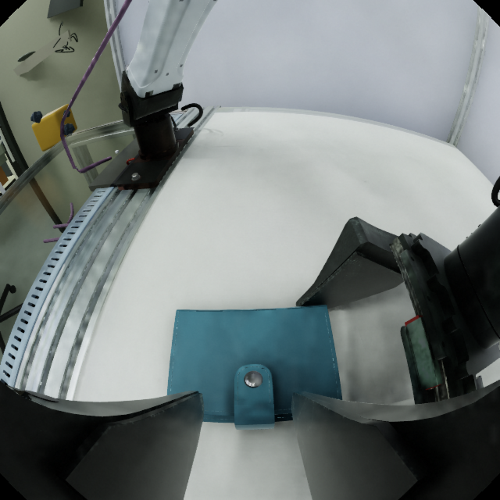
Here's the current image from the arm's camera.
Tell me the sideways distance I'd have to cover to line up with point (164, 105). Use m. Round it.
0.12 left

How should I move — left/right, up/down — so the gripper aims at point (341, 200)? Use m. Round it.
0.11 right, 0.07 up

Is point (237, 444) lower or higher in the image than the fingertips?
lower

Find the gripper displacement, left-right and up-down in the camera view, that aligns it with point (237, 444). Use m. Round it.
0.01 left, 0.07 down

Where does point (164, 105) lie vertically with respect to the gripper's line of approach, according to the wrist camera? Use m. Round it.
0.21 up

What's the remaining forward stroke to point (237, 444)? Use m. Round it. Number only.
0.01

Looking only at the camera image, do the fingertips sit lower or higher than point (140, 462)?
higher

